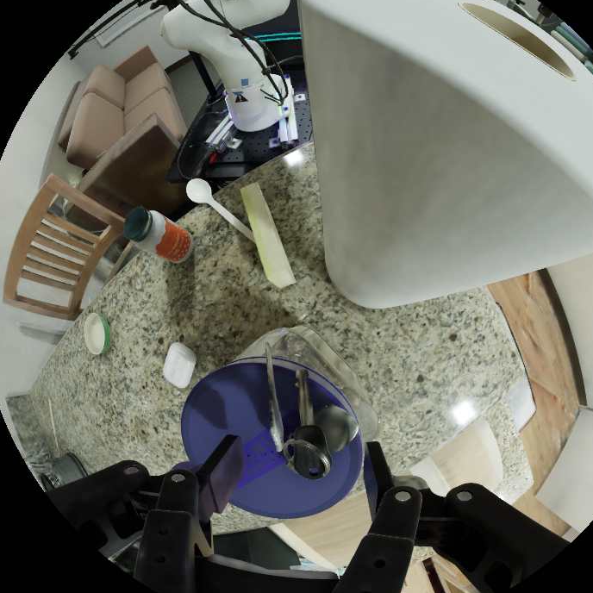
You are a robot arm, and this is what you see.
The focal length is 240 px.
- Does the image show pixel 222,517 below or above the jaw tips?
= below
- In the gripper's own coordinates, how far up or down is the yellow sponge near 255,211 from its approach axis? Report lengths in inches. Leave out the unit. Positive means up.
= 7.0
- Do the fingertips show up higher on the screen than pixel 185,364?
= no
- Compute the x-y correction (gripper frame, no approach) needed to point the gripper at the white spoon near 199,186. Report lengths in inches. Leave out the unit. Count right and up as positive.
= -7.5, 10.4
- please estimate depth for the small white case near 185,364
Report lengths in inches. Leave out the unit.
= 10.5
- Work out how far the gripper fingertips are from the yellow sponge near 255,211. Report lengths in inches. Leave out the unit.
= 8.9
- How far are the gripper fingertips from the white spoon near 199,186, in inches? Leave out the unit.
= 14.9
